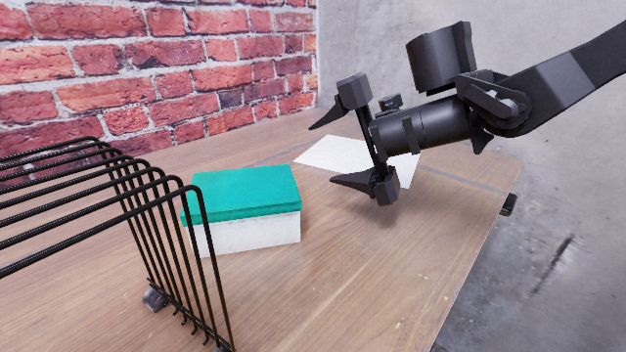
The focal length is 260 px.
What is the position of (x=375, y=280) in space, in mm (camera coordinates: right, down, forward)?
(83, 139, 342)

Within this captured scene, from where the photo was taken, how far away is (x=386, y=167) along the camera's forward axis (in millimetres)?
371

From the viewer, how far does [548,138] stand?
2.044ft

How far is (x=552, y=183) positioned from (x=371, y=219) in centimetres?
54.0

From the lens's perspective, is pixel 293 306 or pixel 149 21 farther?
pixel 149 21

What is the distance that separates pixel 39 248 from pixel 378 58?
3.023 ft

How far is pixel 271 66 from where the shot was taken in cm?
88.8

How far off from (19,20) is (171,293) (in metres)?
0.58

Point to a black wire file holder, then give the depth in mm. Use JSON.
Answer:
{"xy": [155, 303], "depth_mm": 293}

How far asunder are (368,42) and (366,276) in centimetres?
77.4

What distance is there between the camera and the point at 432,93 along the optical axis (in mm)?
304

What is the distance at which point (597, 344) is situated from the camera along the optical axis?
69.6cm

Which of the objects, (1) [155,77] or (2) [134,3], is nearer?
(2) [134,3]

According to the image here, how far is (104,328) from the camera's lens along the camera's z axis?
0.28 meters

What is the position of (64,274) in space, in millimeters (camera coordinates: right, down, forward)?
(-335, 132, 345)

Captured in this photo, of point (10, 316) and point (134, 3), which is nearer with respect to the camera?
point (10, 316)

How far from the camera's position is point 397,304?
0.31 meters

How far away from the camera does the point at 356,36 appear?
0.87 m
